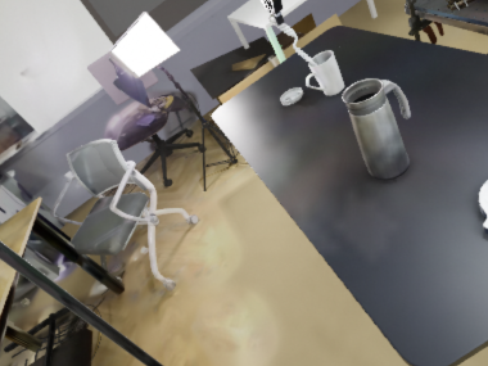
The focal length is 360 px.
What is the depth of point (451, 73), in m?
0.984
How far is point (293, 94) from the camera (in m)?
1.336
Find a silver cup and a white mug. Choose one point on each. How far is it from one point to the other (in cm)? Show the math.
Silver cup: pixel (367, 121), depth ≈ 75.1 cm
White mug: pixel (329, 85), depth ≈ 118.9 cm
Offset across the image ≈ 19.7 cm
Depth offset = 118.9 - 75.1 = 43.8 cm
Straight-line distance = √(offset across the image² + depth offset²) = √(19.7² + 43.8²) = 48.0 cm
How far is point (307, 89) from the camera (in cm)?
132.9
